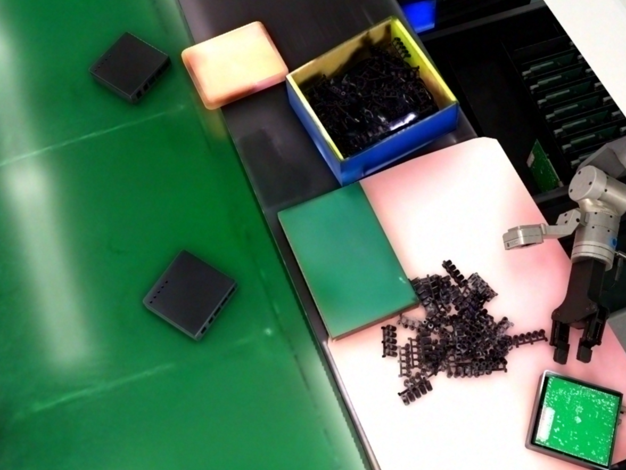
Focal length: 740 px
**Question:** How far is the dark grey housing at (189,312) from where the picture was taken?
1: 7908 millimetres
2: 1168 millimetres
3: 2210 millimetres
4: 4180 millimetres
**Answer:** 2: 1168 millimetres

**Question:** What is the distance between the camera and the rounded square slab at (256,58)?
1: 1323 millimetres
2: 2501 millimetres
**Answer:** 1: 1323 millimetres

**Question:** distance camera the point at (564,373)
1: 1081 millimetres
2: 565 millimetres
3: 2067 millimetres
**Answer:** 1: 1081 millimetres

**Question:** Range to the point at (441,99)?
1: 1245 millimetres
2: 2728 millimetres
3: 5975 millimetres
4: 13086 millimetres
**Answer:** 1: 1245 millimetres

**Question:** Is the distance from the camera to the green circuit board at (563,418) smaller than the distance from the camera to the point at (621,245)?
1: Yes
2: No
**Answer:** 1: Yes

